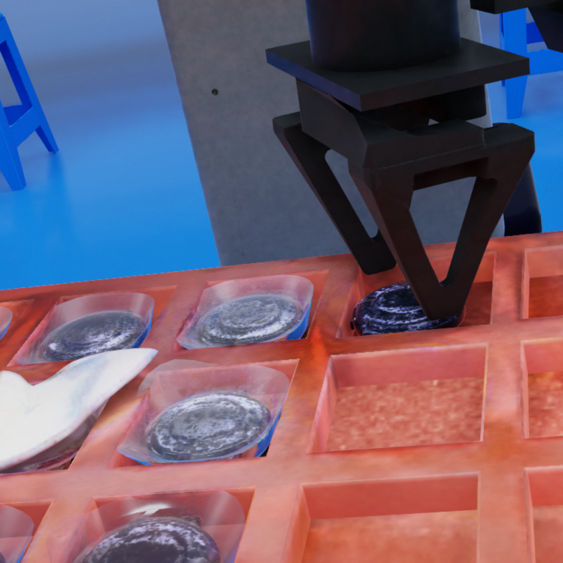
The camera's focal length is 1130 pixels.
Determine the distance from point 202,182 to the round watch at 262,297. Report lengths in m. Format: JSON
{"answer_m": 0.230}
How far is point 410,294 from where the picture was taken (m)? Format: JSON
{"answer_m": 0.476}
So how far is the white cloth at 105,373 from point 505,286 (m)? Format: JSON
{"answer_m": 0.166}
Which one is less deep in the scene, the round watch at 262,297 or the white cloth at 105,373? Format: JSON
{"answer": "white cloth"}
camera to point 202,182 distance pls
Report lengths in m. Format: JSON
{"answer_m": 0.714}
Estimate depth: point 505,286. Report lengths in m. Format: JSON
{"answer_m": 0.465}
Given point 20,315 and point 61,431, return the one farther from the camera. Format: JSON
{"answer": "point 20,315"}
Is point 491,9 at less than 0.9 m from the camera? Format: JSON
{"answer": true}
